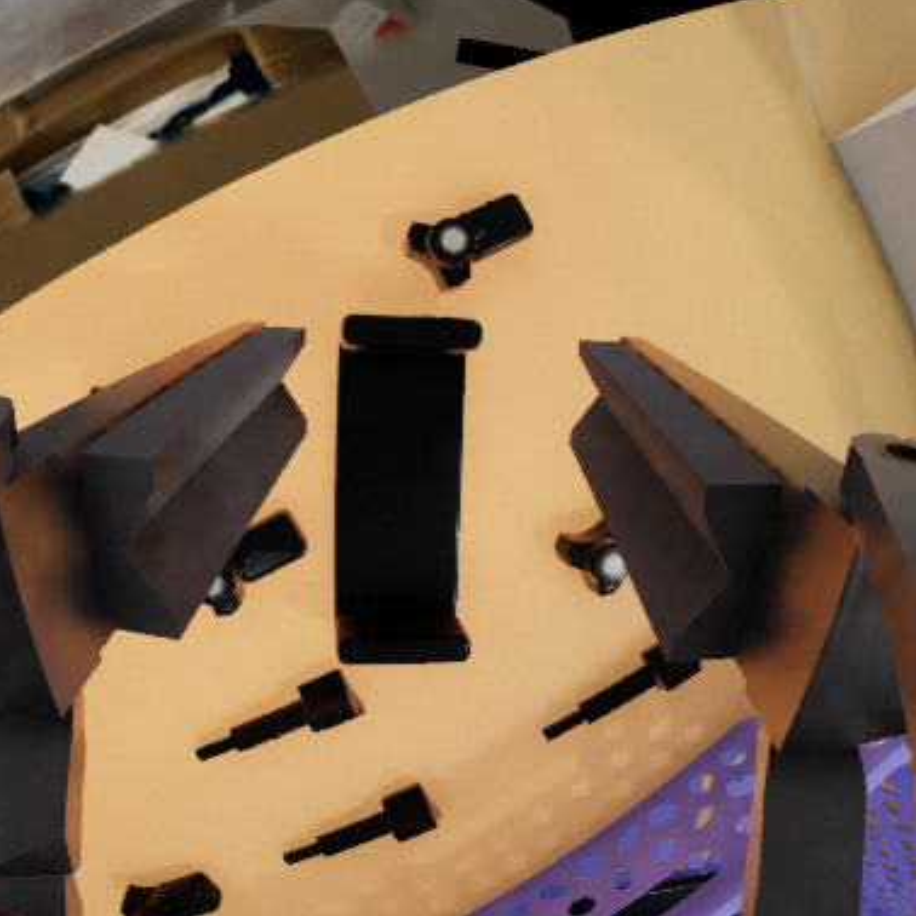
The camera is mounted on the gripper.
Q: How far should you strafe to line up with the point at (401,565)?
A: Estimate: 1.0 centimetres to the left.
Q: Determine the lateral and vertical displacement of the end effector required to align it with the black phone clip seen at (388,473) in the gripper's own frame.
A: Go 1.3 centimetres to the left and 2.9 centimetres down.
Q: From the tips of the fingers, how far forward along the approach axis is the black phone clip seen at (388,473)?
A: 2.6 centimetres more.
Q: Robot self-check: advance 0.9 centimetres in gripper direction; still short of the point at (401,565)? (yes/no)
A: Yes
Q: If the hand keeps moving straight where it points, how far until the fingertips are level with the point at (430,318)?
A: Around 2.1 centimetres forward.
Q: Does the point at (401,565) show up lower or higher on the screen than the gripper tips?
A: In the frame, the point at (401,565) appears lower than the gripper tips.
